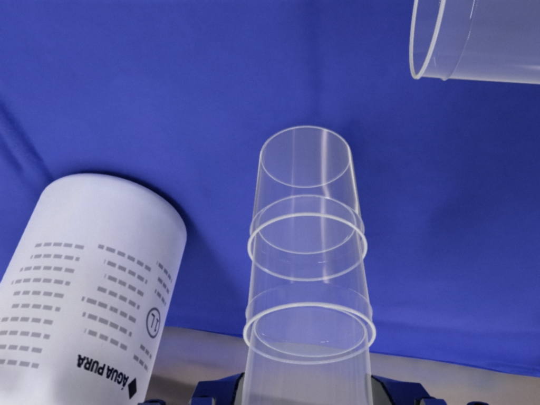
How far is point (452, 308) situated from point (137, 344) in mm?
202

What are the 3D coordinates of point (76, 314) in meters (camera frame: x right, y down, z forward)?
(-0.088, 0.051, 0.274)

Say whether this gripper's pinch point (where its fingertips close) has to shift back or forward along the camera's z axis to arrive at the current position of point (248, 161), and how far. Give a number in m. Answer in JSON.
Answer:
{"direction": "forward", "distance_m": 0.075}

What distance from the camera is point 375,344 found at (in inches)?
17.09

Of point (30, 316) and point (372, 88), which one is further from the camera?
point (30, 316)

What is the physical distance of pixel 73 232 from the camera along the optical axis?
297mm

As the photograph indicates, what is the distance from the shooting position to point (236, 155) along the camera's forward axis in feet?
0.980

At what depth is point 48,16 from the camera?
0.814ft

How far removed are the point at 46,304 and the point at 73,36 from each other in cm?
11.9

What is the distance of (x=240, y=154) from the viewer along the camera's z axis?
298 millimetres

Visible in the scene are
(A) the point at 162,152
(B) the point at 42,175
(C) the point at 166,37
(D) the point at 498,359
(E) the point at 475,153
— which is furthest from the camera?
(D) the point at 498,359

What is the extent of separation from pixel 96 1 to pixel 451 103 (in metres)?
0.149

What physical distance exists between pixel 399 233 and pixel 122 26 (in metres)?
0.177

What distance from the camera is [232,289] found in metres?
0.412

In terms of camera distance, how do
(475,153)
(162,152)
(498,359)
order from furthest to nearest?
(498,359)
(162,152)
(475,153)

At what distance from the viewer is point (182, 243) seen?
343 mm

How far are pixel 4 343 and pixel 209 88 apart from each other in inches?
5.65

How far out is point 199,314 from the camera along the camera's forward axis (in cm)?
45.3

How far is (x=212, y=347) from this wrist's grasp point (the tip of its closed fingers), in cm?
24.3

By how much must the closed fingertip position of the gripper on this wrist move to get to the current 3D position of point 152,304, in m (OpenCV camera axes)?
(-0.072, -0.016, 0.078)

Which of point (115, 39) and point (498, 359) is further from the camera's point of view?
point (498, 359)

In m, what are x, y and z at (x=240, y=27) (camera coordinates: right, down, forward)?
(-0.011, -0.068, 0.236)

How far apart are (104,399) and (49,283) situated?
5.9 cm

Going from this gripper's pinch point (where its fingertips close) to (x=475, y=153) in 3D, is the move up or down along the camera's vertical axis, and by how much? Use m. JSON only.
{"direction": "up", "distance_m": 0.089}

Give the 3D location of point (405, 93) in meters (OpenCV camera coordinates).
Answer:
(0.056, -0.045, 0.248)

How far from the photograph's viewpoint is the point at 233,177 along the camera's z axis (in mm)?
313

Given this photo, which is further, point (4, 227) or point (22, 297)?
point (4, 227)
